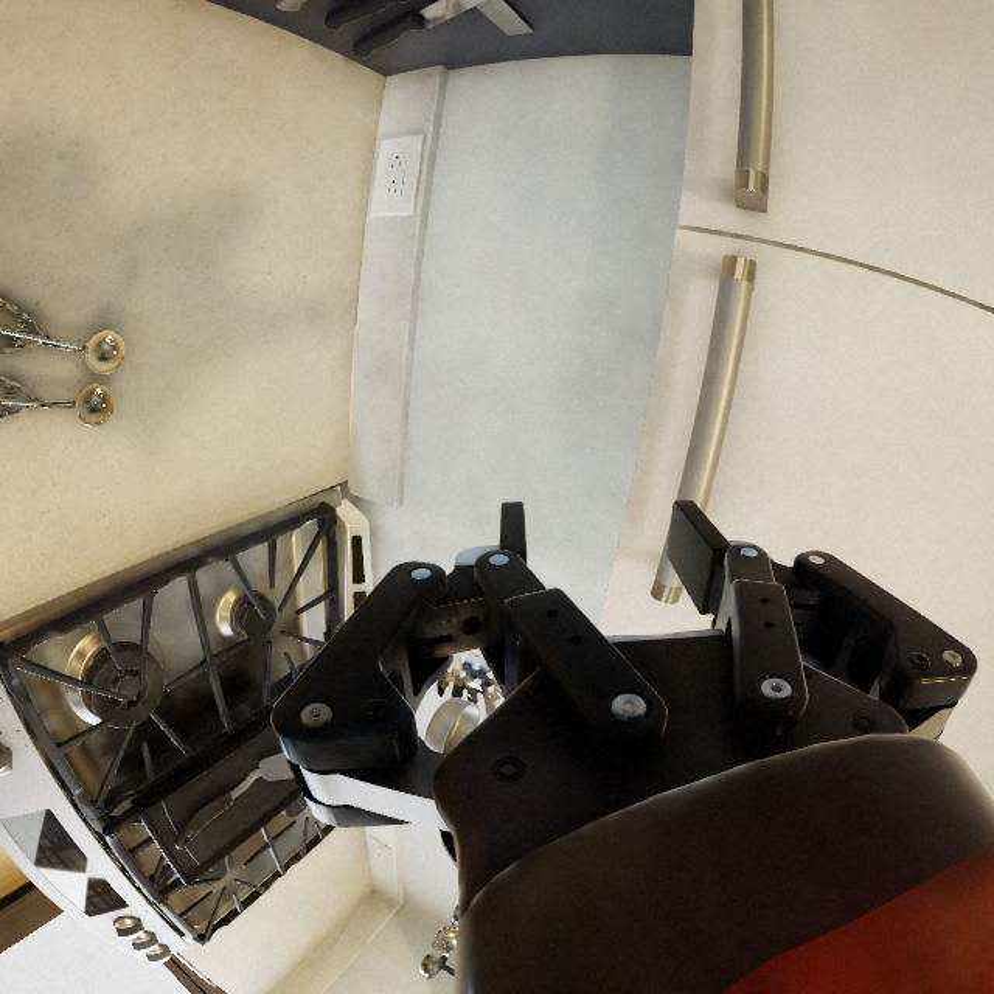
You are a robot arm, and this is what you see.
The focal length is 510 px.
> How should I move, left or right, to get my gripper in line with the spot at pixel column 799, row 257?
right
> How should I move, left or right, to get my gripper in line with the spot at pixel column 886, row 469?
right
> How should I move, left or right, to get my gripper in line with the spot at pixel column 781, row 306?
right
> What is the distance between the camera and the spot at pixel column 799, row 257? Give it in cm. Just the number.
20.1
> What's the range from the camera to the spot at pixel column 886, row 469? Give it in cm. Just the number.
20.6
